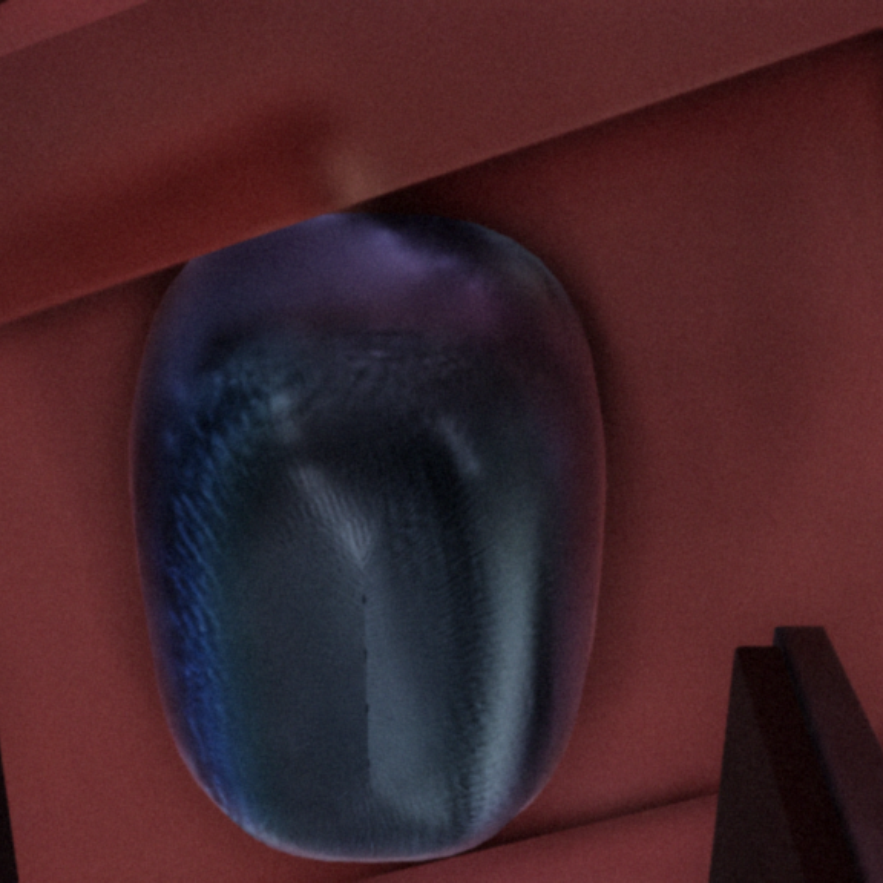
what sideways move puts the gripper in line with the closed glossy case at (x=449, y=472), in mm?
Right 7 millimeters
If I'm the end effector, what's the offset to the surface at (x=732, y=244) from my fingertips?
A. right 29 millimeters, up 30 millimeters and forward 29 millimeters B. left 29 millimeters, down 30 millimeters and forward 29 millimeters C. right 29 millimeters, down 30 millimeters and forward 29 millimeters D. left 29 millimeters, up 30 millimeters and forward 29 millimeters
A
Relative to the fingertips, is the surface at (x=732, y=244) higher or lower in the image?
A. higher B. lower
A
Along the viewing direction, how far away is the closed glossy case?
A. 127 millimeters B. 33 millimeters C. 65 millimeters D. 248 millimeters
A
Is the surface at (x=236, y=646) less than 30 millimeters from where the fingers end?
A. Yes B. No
A
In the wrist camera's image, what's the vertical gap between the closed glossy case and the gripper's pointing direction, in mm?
Up 19 millimeters
